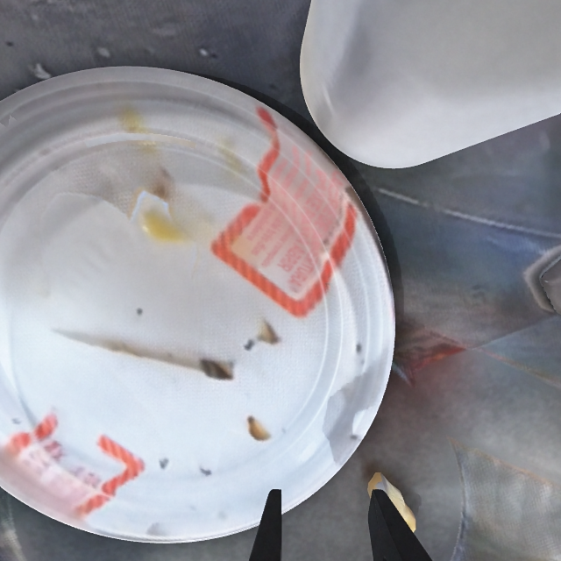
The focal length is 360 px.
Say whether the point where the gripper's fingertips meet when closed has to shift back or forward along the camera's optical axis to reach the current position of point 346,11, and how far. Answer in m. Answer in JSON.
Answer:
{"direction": "back", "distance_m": 0.039}

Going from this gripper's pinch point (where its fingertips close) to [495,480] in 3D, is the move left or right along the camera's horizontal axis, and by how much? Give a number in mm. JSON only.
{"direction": "right", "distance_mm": 79}

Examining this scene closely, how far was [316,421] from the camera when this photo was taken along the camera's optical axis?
0.137m

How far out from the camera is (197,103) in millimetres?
115

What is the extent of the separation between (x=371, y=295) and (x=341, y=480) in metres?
0.082

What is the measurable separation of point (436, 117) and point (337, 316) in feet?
0.253

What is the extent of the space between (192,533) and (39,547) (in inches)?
2.70

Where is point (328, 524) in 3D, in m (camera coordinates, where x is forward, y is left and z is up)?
(0.153, -0.021, -0.105)

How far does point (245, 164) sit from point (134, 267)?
5.4 cm

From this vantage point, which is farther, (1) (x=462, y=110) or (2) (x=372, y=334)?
(2) (x=372, y=334)

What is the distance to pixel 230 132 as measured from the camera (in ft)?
0.388

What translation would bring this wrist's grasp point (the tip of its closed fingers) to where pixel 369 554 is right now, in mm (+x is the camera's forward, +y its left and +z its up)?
(52, -26, -55)

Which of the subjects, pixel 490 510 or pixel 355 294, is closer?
pixel 355 294

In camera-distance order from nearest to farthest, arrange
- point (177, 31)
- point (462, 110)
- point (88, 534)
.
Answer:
point (462, 110) < point (177, 31) < point (88, 534)

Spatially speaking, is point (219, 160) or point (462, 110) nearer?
point (462, 110)

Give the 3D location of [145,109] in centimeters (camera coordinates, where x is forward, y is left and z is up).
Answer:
(11.6, 4.4, 5.6)

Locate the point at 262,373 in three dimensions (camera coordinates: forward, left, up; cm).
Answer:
(13.7, 0.7, -3.6)

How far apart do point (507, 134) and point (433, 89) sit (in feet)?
0.299

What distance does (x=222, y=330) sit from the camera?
0.134m

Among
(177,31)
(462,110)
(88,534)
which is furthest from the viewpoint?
(88,534)

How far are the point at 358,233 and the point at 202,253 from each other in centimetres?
5.6

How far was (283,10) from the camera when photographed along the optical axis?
121 mm

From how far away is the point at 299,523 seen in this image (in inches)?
6.00

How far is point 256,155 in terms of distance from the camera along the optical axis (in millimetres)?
120

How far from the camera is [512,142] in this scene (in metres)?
0.131

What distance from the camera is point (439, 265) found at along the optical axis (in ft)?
0.450

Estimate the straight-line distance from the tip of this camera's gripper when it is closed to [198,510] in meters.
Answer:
0.063
